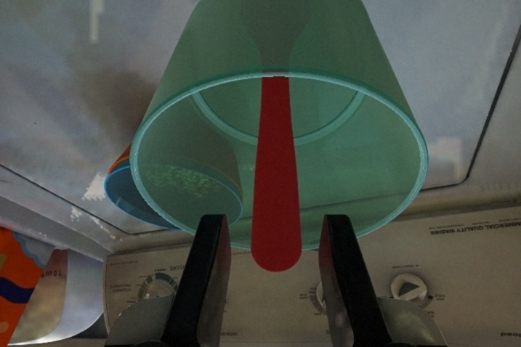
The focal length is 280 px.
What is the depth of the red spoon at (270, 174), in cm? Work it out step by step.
Physical size ≈ 1.8 cm
Edges: (255, 174), (297, 174)
Apparent size = 297 - 255 = 42 px
Depth = focal length * physical size / apparent size = 280 * 1.8 / 42 = 12.0 cm
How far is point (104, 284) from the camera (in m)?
0.50
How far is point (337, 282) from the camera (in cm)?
6.2
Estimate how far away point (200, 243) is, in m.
0.07
